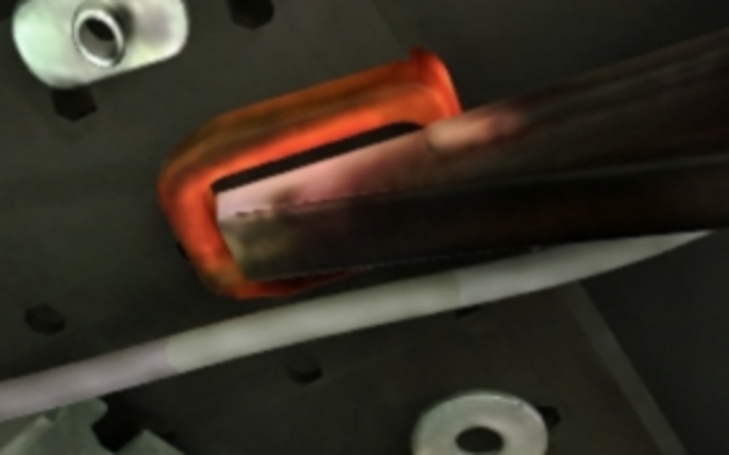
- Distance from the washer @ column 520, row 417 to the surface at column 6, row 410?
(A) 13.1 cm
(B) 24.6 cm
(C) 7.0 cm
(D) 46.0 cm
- C
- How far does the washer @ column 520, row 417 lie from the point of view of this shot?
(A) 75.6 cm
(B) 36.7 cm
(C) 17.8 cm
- C
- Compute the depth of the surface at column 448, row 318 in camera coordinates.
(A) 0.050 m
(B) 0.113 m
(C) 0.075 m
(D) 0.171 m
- D
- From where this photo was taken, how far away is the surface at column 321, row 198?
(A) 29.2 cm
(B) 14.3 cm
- B
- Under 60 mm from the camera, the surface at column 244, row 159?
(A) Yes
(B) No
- B
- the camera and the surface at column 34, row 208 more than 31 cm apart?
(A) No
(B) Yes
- A
